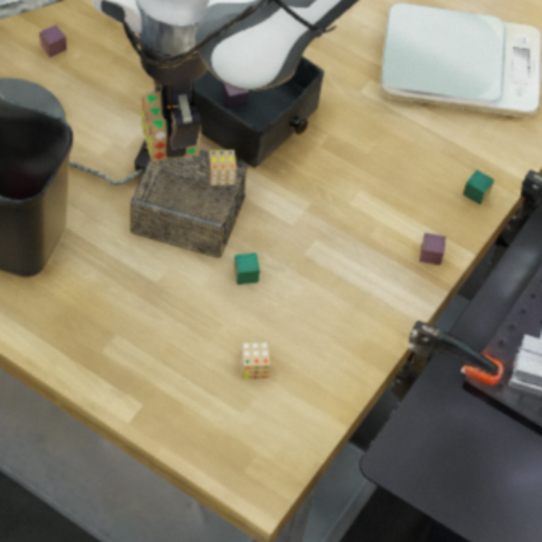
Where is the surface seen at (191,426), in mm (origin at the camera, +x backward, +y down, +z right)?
(-1533, 165, -85)

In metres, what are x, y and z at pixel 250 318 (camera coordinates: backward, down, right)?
(-1.615, 0.054, -0.023)

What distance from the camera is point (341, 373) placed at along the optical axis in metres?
1.584

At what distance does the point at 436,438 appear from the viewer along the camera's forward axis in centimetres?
154.8

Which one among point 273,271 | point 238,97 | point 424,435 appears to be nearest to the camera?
point 424,435

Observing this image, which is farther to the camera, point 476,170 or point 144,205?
point 476,170

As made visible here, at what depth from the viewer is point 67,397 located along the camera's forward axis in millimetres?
1542

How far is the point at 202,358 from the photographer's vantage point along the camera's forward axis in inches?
62.26

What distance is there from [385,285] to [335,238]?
0.278 feet

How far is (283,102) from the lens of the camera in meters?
1.788

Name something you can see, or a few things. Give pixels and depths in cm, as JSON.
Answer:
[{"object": "kitchen scale", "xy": [486, 67], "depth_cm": 182.3}, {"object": "black trash bin", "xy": [14, 135], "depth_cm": 158.7}, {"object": "mesh basket", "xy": [183, 202], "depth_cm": 162.4}, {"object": "small cube", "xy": [259, 365], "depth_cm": 154.7}, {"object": "patterned cube", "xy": [152, 102], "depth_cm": 158.2}]

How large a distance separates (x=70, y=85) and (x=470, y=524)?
0.736 metres

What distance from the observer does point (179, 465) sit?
150.6 cm

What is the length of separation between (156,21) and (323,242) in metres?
0.389

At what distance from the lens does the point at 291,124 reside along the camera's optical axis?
5.684 feet

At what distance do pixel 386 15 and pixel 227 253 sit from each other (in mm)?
447

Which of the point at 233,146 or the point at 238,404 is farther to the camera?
the point at 233,146

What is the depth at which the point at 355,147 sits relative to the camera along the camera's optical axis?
5.797 feet
